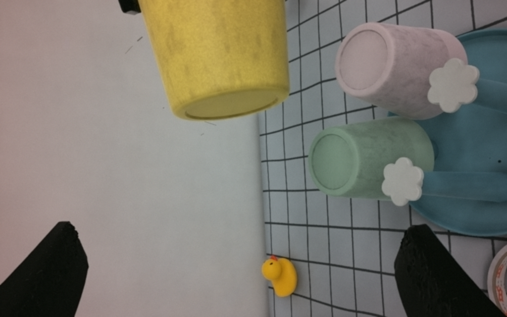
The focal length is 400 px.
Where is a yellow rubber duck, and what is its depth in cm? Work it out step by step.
Position in the image: (278, 274)
Edges: (270, 258), (293, 291)
Size in pixels = √((293 − 270)² + (291 − 258)²) = 40 px
Real size ≈ 5.3 cm
Depth = focal length × real size ÷ size in pixels = 400 × 5.3 ÷ 40 = 53.0 cm
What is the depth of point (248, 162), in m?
0.616
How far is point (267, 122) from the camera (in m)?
0.616
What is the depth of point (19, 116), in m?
0.445
